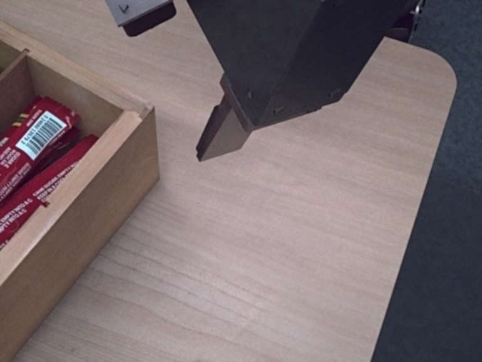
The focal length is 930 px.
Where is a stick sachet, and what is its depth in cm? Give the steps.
Location: (22, 153)
Opposite edges: (12, 134), (40, 160)
Size in pixels = sqrt((40 - 12)^2 + (160 - 134)^2) = 38 px
True size: about 2.1 cm
Distance from the camera = focal length * true size / size in pixels = 930 * 2.1 / 38 = 51.4 cm
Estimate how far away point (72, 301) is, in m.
0.515
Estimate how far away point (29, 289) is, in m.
0.469
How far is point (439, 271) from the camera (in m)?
1.279
